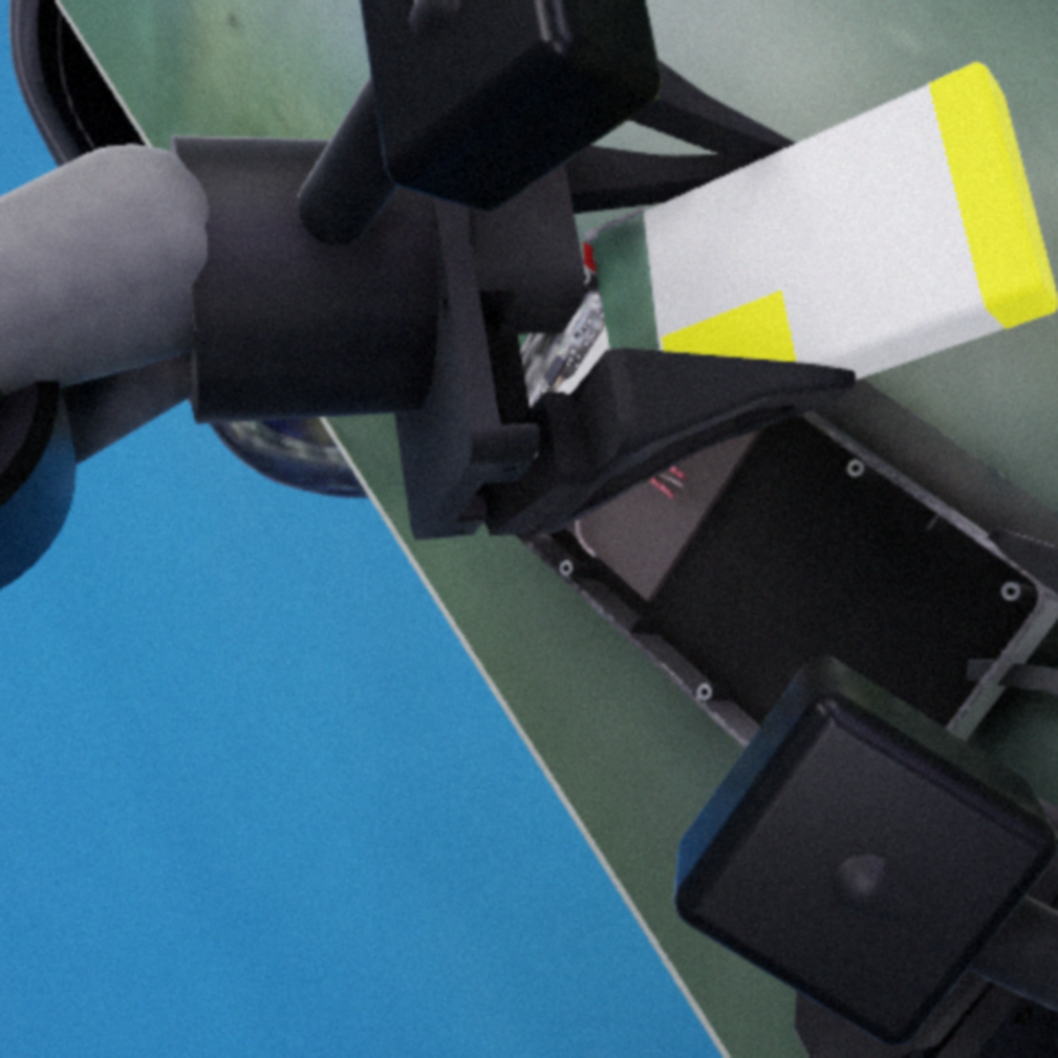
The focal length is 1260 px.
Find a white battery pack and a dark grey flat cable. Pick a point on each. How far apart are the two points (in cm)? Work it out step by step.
White battery pack: pixel (737, 254), depth: about 30.4 cm
Dark grey flat cable: pixel (1039, 682), depth: about 29.5 cm
Gap across the image: about 12.4 cm
Depth gap = 30.4 - 29.5 = 0.9 cm
Straight-line distance = sqrt(gap across the image^2 + depth gap^2) = sqrt(12.4^2 + 0.9^2) = 12.4 cm
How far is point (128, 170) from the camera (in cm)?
22.3
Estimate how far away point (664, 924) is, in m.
0.354
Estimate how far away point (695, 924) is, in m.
0.182
